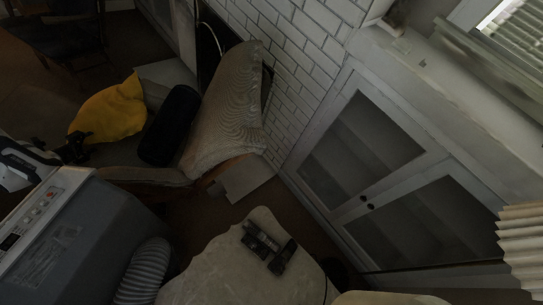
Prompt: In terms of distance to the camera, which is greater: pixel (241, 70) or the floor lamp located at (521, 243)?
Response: pixel (241, 70)

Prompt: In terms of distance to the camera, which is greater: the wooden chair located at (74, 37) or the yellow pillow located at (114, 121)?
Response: wooden chair

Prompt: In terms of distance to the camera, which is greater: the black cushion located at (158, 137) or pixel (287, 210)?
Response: pixel (287, 210)

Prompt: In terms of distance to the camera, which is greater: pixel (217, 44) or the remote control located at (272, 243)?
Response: pixel (217, 44)

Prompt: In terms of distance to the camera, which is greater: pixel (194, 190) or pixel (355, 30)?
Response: pixel (194, 190)

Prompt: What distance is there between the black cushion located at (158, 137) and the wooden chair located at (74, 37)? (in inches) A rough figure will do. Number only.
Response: 47

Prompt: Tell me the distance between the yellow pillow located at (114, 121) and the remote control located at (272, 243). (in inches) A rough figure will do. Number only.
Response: 36

